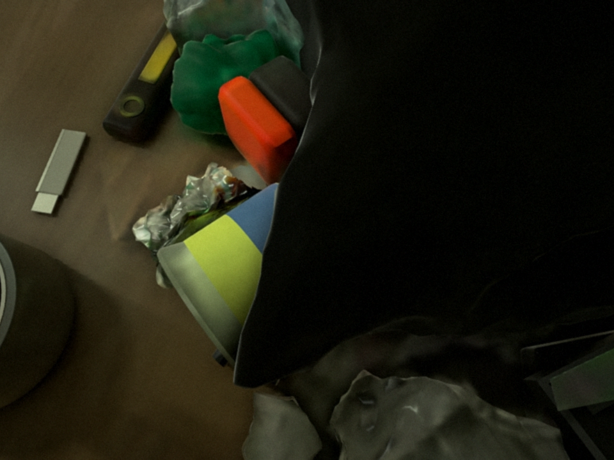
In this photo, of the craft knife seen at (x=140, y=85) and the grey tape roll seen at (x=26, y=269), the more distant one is the craft knife.
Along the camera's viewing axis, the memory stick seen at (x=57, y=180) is 9 in out.
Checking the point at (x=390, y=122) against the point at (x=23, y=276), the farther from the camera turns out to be the point at (x=23, y=276).
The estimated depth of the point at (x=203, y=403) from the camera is 7 in.
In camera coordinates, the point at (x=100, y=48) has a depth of 10 in.
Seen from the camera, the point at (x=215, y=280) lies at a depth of 6 in.
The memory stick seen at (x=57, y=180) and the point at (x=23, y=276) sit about 3 in from each other.
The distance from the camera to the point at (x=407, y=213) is 5 in.
